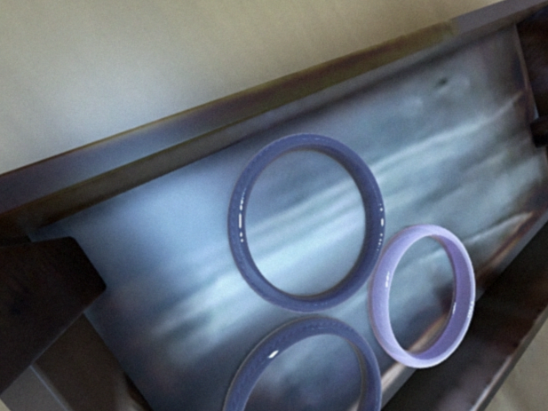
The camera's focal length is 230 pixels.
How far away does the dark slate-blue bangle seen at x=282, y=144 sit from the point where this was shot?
0.081 meters.
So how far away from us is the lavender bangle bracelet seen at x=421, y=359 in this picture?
Approximately 0.104 meters.
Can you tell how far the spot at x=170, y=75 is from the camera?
Close to 0.083 meters.
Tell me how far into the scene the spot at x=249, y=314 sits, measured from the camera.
Close to 0.081 meters.
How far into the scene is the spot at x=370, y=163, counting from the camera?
That's 0.109 meters.
